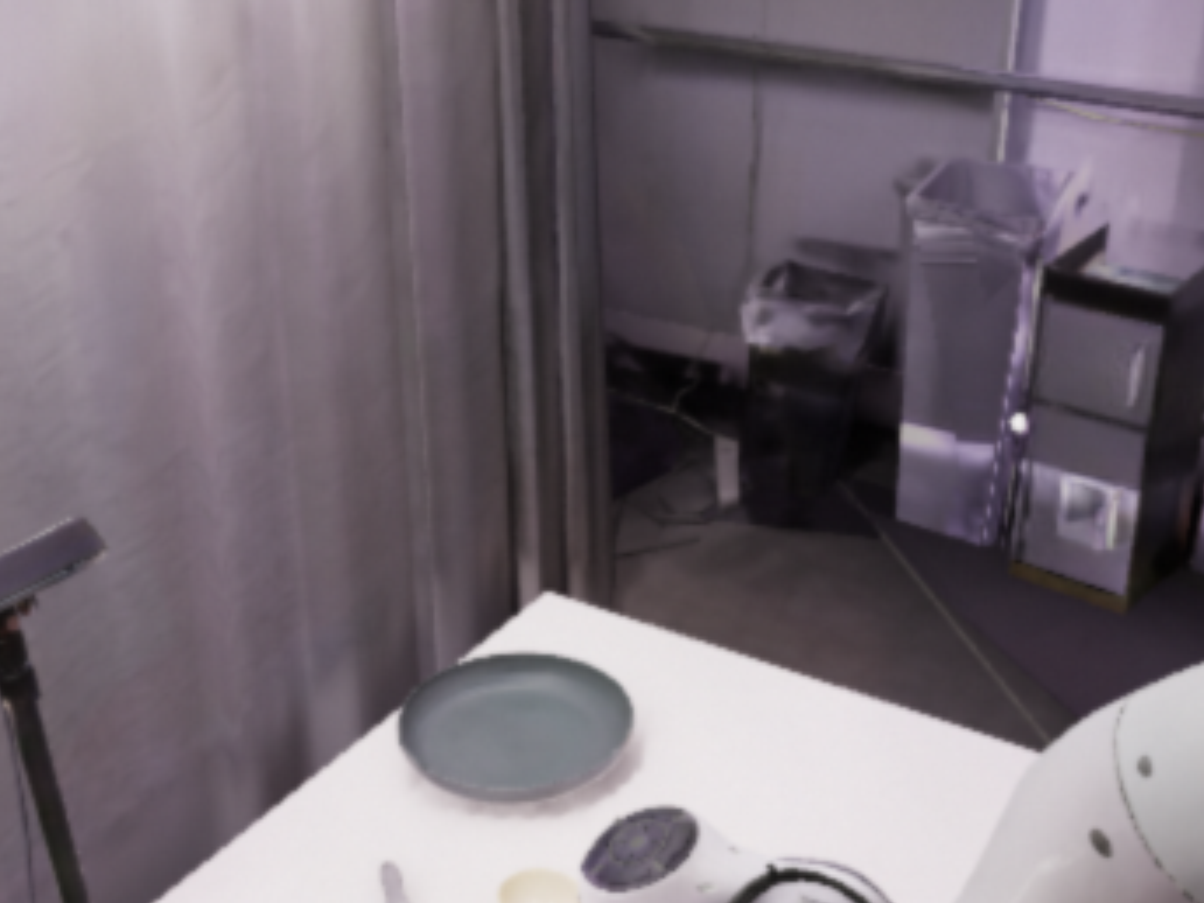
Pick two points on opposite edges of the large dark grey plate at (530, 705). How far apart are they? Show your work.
Physical size ≈ 25.0 cm
Edge pixels: (396, 728), (633, 728)
Size in the image = 633 - 396 = 237 px
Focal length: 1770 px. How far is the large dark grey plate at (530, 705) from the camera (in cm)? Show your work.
Distance = focal length × physical size / size in the image = 1770 × 25.0 / 237 = 186.7 cm
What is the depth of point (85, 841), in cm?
227.2
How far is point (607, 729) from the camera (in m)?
1.887
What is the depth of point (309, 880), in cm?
168.9
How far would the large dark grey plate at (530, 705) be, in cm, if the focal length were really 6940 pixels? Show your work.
Distance = focal length × physical size / size in the image = 6940 × 25.0 / 237 = 732.1 cm
